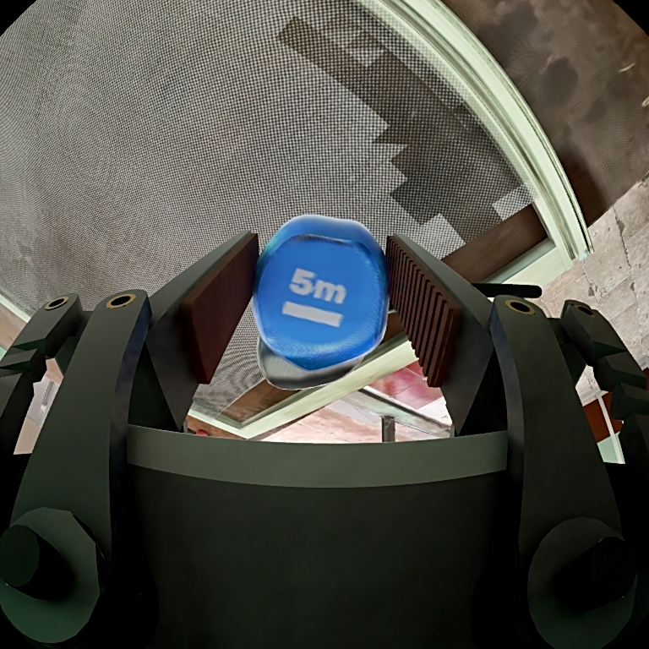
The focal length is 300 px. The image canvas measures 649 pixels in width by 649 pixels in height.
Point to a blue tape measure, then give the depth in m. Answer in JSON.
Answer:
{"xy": [318, 308], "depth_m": 0.113}

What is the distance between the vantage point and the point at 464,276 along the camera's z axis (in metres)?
0.29

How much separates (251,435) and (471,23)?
753mm

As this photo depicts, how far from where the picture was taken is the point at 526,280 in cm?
26.3

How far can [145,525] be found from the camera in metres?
0.02

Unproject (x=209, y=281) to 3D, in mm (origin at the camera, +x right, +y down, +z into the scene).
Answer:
(-28, -10, 68)

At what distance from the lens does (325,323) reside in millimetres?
116

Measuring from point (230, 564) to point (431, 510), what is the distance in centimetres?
1.7

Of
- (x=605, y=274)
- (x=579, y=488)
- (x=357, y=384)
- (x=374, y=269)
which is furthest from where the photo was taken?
(x=605, y=274)

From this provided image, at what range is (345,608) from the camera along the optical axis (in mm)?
14

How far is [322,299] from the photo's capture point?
0.364 ft

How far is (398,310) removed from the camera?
0.10 m

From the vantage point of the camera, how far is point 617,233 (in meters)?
0.93

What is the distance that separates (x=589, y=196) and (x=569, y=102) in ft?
0.33

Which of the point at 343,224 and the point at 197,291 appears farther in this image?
the point at 343,224

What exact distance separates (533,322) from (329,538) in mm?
44

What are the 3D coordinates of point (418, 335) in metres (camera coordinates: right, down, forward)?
(0.025, 0.003, 0.077)

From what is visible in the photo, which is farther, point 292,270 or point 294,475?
point 292,270
